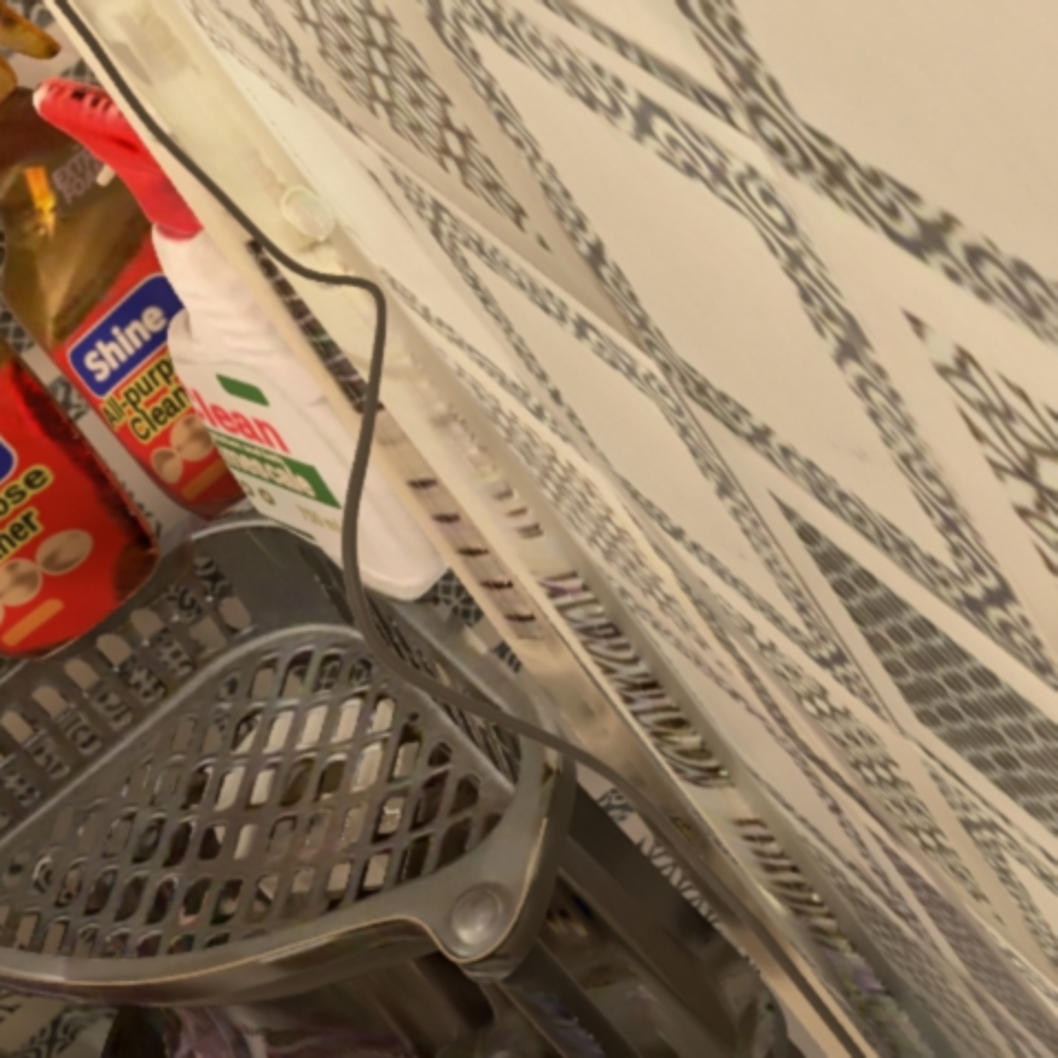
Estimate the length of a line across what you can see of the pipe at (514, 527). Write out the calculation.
Real span ~ 2.3 cm
Opposite edges: (491, 546), (546, 504)
Span in pixels = sqrt((546 - 491)**2 + (546 - 504)**2) = 69 px
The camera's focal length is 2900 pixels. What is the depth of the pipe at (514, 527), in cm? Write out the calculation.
Distance from the camera = focal length * real span / span in pixels = 2900 * 2.3 / 69 = 96.7 cm
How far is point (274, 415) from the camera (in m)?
1.10
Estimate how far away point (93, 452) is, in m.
1.21
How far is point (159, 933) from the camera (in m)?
1.22
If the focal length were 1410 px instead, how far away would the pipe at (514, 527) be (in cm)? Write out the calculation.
Distance from the camera = focal length * real span / span in pixels = 1410 * 2.3 / 69 = 47.0 cm
